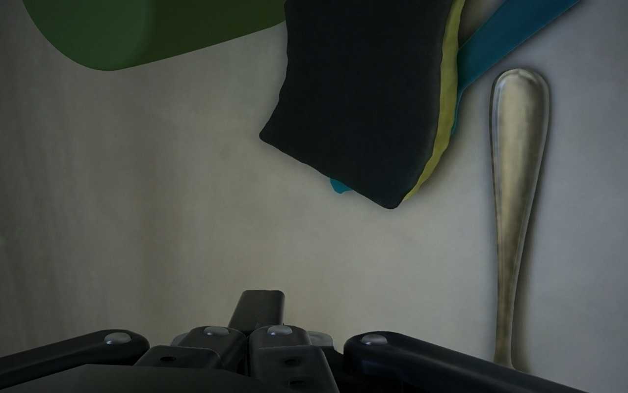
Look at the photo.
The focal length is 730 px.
(1) How far is the silver fork at x=521, y=119 from where the picture was taken, in cm? No need to be exact. Format: JSON
Solution: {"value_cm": 27}
(2) In terms of depth, which comes first from the camera: point x=468, y=103 or point x=342, y=275? Format: JSON
Solution: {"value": "point x=468, y=103"}
(3) camera to point x=123, y=86 longer than camera to point x=404, y=165? Format: JSON
Solution: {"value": true}
